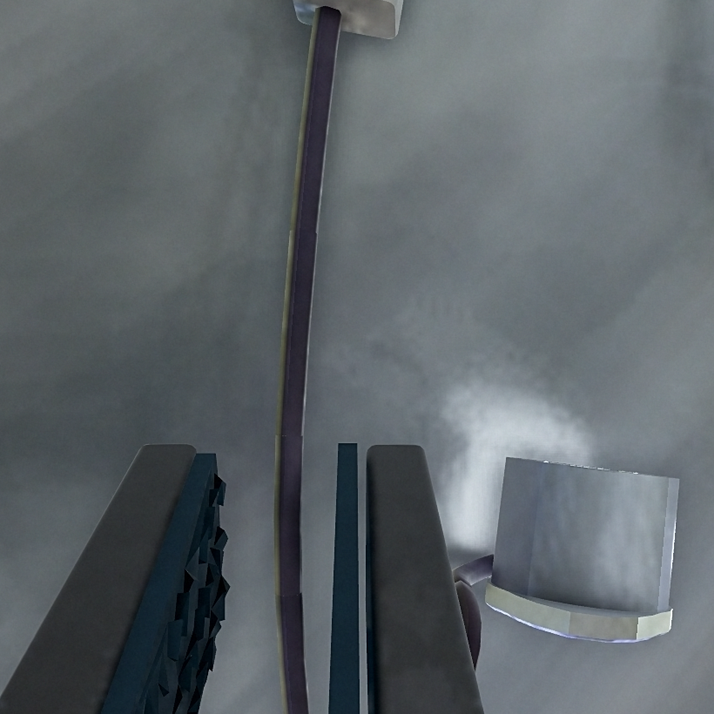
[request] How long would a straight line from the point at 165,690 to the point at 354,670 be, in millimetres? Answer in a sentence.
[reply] The vector from the point at 165,690 to the point at 354,670 has a length of 15 mm.
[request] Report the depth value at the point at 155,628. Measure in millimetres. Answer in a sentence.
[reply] From the viewpoint of this photo, the point at 155,628 is 75 mm away.
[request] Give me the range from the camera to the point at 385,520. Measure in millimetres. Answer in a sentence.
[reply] The range from the camera to the point at 385,520 is 90 mm.
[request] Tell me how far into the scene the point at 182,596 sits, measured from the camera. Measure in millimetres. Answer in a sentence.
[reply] In this image, the depth of the point at 182,596 is roughly 83 mm.
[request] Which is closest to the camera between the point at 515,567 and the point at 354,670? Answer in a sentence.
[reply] Depth-wise, of the point at 515,567 and the point at 354,670, the nearer is the point at 354,670.
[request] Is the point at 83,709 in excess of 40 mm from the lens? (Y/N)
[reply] Y
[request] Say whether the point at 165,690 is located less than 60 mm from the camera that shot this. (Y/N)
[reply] N
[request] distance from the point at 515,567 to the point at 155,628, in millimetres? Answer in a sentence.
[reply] The real-world distance between the point at 515,567 and the point at 155,628 is approximately 65 mm.
